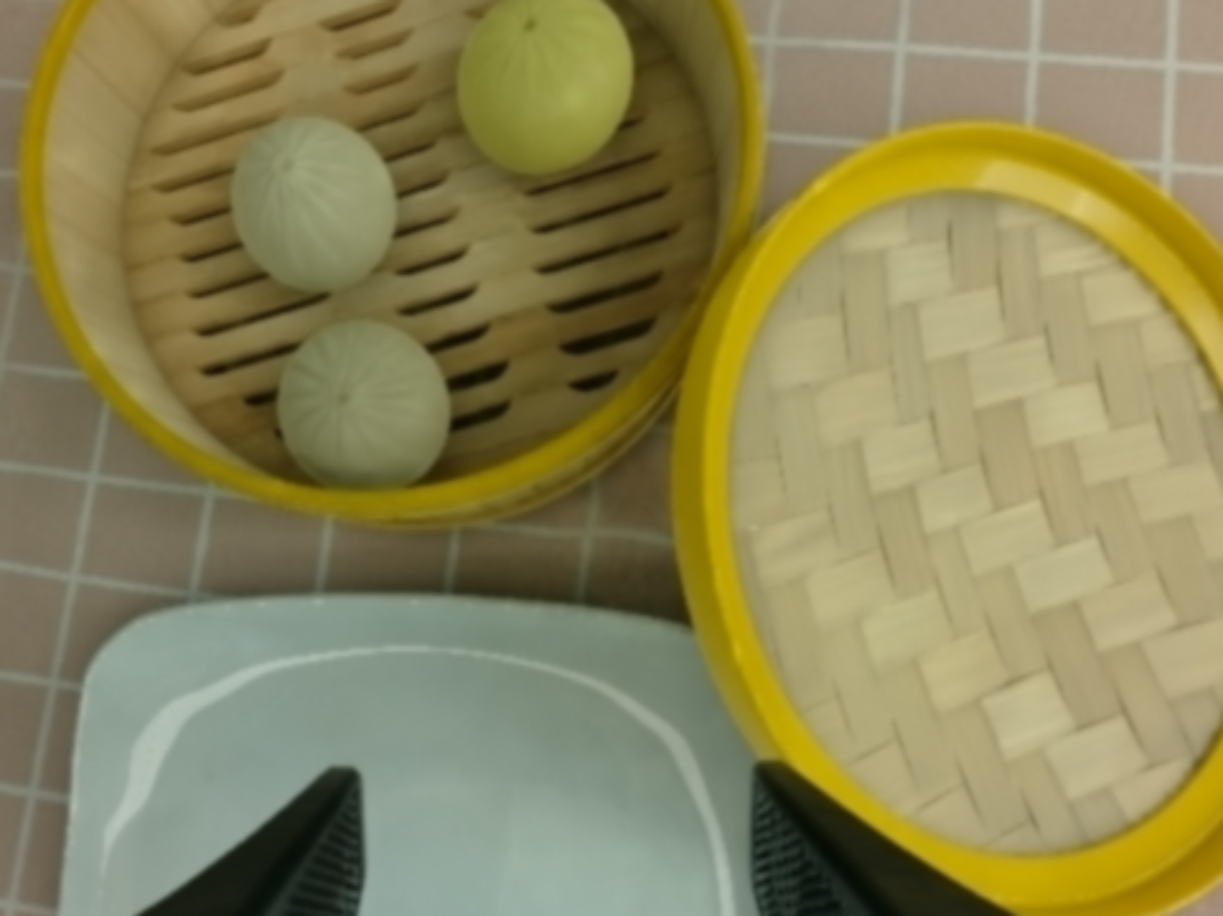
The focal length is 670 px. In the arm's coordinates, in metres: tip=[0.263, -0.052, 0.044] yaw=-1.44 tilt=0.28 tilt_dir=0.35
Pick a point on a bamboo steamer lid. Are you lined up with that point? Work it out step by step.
Bamboo steamer lid: pixel (1094, 675)
Where the gripper would land: (572, 681)
Error right in the image ≈ 0.162 m
Error up in the image ≈ 0.006 m
Image right, in the arm's axes = (cos(yaw), sin(yaw)) = (cos(-1.44), sin(-1.44)) = (0.130, -0.991)
Image up, in the arm's axes = (-sin(yaw), cos(yaw)) = (0.991, 0.130)
Move = error right × image right + error up × image up = 0.162 × (0.130, -0.991) + 0.006 × (0.991, 0.130) = (0.027, -0.160) m
Goal = tip + move = (0.263, -0.052) + (0.027, -0.160) = (0.290, -0.212) m
Length of the move = √(0.027² + (-0.160)²) = 0.162 m
Lined up (within 0.02 m)? 0.162 ≥ 0.02, so no
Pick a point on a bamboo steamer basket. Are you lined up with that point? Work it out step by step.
Bamboo steamer basket: pixel (105, 169)
Where the gripper would land: (572, 681)
Error right in the image ≈ -0.158 m
Error up in the image ≈ 0.176 m
Image right, in the arm's axes = (cos(yaw), sin(yaw)) = (cos(-1.44), sin(-1.44)) = (0.130, -0.991)
Image up, in the arm's axes = (-sin(yaw), cos(yaw)) = (0.991, 0.130)
Move = error right × image right + error up × image up = -0.158 × (0.130, -0.991) + 0.176 × (0.991, 0.130) = (0.154, 0.179) m
Goal = tip + move = (0.263, -0.052) + (0.154, 0.179) = (0.417, 0.127) m
Length of the move = √(0.154² + 0.179²) = 0.236 m
Lined up (within 0.02 m)? 0.236 ≥ 0.02, so no
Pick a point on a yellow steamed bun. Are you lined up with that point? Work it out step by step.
Yellow steamed bun: pixel (568, 39)
Where the gripper would land: (572, 681)
Error right in the image ≈ 0.002 m
Error up in the image ≈ 0.191 m
Image right, in the arm's axes = (cos(yaw), sin(yaw)) = (cos(-1.44), sin(-1.44)) = (0.130, -0.991)
Image up, in the arm's axes = (-sin(yaw), cos(yaw)) = (0.991, 0.130)
Move = error right × image right + error up × image up = 0.002 × (0.130, -0.991) + 0.191 × (0.991, 0.130) = (0.190, 0.023) m
Goal = tip + move = (0.263, -0.052) + (0.190, 0.023) = (0.453, -0.029) m
Length of the move = √(0.190² + 0.023²) = 0.191 m
Lined up (within 0.02 m)? 0.191 ≥ 0.02, so no
